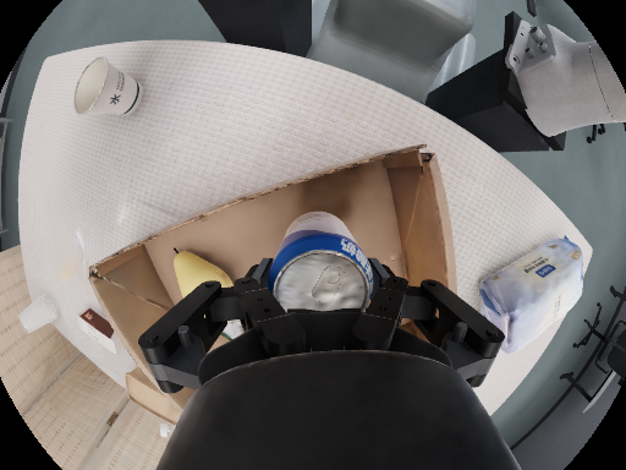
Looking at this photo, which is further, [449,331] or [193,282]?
[193,282]

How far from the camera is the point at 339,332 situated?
7.9cm

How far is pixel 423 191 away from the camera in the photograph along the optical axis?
18.2 centimetres

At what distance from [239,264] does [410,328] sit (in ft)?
0.82

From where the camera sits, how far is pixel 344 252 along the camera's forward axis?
124 mm

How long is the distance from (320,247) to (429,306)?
6.6cm

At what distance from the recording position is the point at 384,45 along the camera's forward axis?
1.079ft

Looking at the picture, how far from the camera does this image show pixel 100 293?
18.8 cm

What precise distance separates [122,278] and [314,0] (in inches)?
33.08

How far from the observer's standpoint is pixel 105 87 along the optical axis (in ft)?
0.52

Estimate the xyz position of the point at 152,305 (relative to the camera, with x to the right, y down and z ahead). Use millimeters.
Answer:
(-220, 96, 262)

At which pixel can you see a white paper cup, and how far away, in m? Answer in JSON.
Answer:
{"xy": [100, 77], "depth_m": 0.173}

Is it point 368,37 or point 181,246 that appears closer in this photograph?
point 181,246

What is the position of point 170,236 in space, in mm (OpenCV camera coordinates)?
(-191, 2, 278)

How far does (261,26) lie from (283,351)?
0.45 meters

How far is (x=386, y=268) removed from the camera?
14.8cm

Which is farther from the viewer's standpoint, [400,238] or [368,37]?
[368,37]

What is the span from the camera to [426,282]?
0.375 feet
